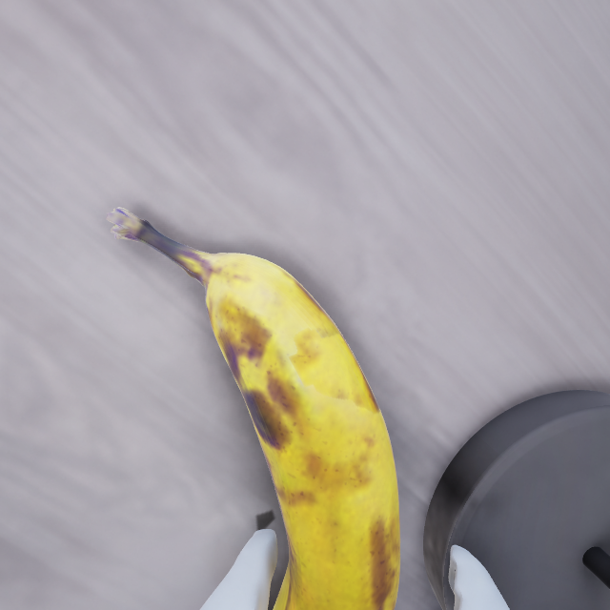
Operator: How far does the camera sit from pixel <336, 506>? Tell me briefly.
Robot: It's roughly 9.3 centimetres from the lens.
Operator: How far does the camera sit from pixel <492, 298>? Tell me briefly.
Robot: It's roughly 12.9 centimetres from the lens.
Operator: How far does the camera sit from pixel <450, 253>? Tell me briefly.
Robot: It's roughly 12.4 centimetres from the lens.
Operator: How far does the camera sit from the yellow banana located at <321, 442>? Tell me briefly.
Robot: It's roughly 8.9 centimetres from the lens.
Operator: How far does the camera sit from pixel <410, 186>? Tell me briefly.
Robot: It's roughly 11.9 centimetres from the lens.
